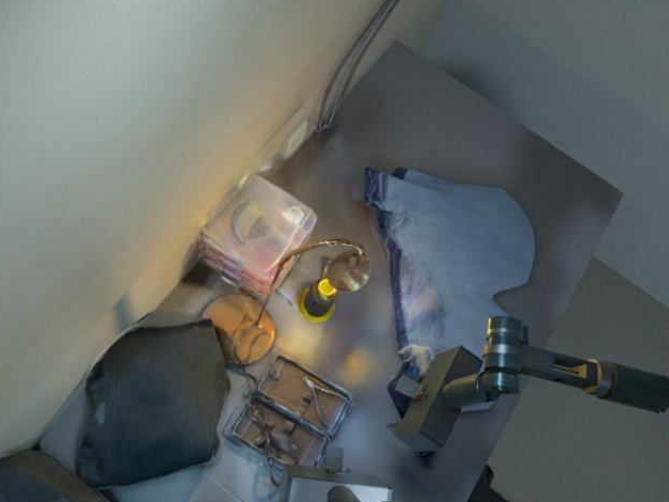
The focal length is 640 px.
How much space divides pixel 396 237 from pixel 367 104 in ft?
1.140

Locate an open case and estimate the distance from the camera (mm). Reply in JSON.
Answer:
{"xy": [291, 421], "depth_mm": 1133}

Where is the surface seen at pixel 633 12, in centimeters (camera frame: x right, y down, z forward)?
(74.9, -59.8, 160.0)

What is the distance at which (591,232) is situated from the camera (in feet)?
4.743

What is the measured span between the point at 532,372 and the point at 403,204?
0.569 meters

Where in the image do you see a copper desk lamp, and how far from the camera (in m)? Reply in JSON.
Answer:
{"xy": [347, 265], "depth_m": 0.994}

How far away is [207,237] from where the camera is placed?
1.109 meters

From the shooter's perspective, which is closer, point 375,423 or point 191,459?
point 191,459

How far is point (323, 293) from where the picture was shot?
1144mm

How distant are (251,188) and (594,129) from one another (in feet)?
4.044

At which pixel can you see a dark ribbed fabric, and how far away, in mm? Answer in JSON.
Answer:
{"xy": [190, 385], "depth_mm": 1058}

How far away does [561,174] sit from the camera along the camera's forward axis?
1496 mm

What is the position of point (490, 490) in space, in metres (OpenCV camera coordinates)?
(0.399, 0.613, 1.630)

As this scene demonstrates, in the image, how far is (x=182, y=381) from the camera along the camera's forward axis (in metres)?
1.056

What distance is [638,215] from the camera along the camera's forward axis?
2.072 metres

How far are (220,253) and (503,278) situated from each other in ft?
1.935

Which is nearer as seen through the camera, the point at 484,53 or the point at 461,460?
the point at 461,460

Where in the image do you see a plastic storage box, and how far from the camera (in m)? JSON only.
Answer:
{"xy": [259, 245], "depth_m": 1.123}

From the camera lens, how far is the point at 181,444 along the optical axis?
102.3cm

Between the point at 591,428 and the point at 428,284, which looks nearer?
the point at 428,284

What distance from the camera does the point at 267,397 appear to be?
1.131m
